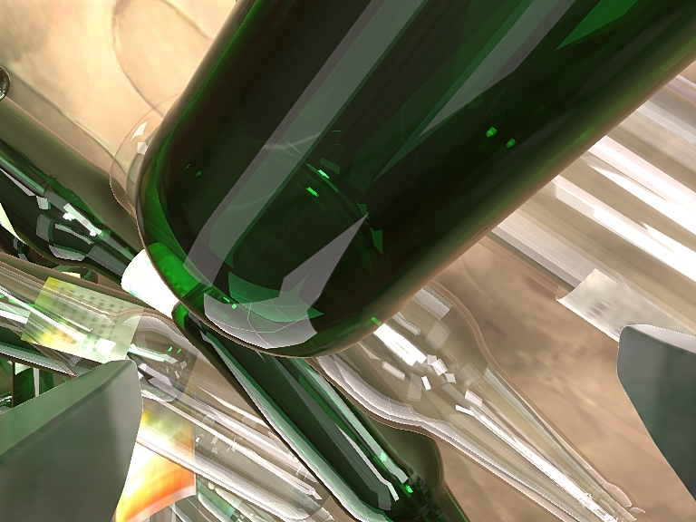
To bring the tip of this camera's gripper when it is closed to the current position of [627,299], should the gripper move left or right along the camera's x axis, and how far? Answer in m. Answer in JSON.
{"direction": "right", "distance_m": 0.059}

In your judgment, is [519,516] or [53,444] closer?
[53,444]

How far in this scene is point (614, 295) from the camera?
0.464 feet

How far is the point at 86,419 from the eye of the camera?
3.32 inches

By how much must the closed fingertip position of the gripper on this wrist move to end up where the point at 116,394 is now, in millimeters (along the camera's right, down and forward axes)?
(-43, 1, -15)

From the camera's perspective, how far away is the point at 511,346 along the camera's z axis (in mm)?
270

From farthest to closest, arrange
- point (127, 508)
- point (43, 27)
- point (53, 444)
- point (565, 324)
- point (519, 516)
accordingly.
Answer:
1. point (127, 508)
2. point (519, 516)
3. point (43, 27)
4. point (565, 324)
5. point (53, 444)

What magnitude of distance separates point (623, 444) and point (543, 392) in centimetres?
4.0

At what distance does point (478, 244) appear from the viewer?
0.245 metres

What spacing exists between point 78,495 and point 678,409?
89 mm

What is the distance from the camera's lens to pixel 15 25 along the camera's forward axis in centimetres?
34.9

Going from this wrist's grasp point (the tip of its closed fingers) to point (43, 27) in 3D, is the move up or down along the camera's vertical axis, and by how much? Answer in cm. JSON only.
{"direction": "up", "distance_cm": 14.9}

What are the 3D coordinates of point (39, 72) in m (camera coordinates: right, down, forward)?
(-0.188, -0.114, 0.367)

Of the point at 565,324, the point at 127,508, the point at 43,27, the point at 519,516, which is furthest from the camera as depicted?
the point at 127,508

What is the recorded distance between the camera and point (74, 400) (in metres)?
0.084

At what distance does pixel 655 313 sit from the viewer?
0.452 feet

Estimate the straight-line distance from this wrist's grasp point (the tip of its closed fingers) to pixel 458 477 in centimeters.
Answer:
29.2

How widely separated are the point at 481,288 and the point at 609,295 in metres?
0.117

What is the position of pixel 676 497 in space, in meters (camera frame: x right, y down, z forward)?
(0.146, 0.105, 0.268)

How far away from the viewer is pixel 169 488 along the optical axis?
1.403 ft

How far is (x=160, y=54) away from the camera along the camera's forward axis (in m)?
0.289

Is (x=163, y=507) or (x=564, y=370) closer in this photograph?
(x=564, y=370)

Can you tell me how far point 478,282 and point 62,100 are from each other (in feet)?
0.918

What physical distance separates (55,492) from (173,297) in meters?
0.282

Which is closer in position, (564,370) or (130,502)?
(564,370)

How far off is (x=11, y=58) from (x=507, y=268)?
33.1 cm

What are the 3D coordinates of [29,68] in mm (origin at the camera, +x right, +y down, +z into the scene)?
(-196, -118, 371)
